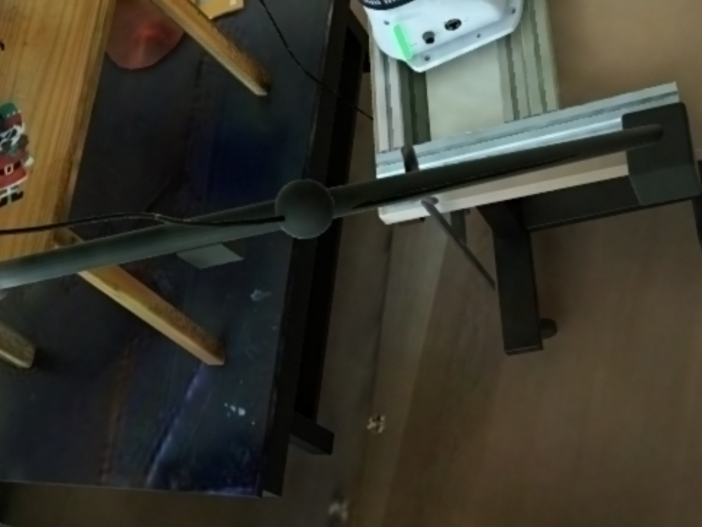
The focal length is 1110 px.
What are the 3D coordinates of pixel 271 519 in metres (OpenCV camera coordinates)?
(-0.160, 0.513, 2.210)

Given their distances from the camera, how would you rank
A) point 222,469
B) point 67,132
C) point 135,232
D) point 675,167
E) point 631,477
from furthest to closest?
point 631,477 → point 222,469 → point 67,132 → point 675,167 → point 135,232

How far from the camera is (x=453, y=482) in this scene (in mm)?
2091

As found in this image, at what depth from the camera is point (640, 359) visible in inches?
80.28

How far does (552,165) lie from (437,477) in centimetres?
105.7

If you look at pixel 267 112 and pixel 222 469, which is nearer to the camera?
pixel 222 469

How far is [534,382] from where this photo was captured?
2.101 m

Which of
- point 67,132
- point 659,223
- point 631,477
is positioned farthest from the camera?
point 659,223

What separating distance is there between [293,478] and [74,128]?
0.982 m

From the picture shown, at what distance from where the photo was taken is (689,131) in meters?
1.397

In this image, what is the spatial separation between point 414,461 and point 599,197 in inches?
24.21

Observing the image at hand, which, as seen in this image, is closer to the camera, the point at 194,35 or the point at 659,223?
the point at 194,35

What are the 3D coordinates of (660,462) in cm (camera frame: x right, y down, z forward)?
(54.8, 35.2, 195.7)

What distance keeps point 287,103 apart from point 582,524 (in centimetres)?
93.6

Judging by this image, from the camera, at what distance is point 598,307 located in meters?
2.107

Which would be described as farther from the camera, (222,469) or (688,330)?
(688,330)

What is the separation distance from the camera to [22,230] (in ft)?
2.942

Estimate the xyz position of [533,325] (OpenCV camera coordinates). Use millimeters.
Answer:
(337, 114, 2049)

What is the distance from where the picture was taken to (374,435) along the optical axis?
2191mm

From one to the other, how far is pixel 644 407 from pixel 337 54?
2.942 feet

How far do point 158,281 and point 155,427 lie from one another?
27.8 centimetres

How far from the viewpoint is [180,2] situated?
1.819 m

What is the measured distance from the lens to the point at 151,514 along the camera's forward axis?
232.2 centimetres
